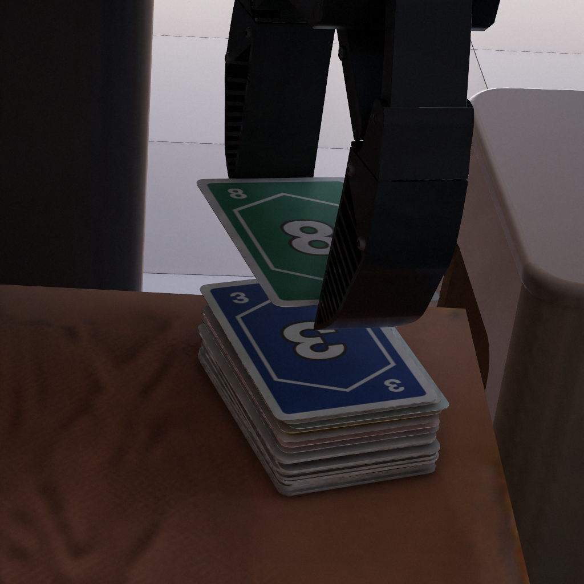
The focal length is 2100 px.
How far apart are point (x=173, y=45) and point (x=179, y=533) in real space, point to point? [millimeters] 2033 mm
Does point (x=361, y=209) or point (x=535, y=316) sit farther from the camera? point (x=535, y=316)
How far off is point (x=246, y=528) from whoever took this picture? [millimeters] 637 mm
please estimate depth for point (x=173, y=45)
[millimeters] 2627 mm
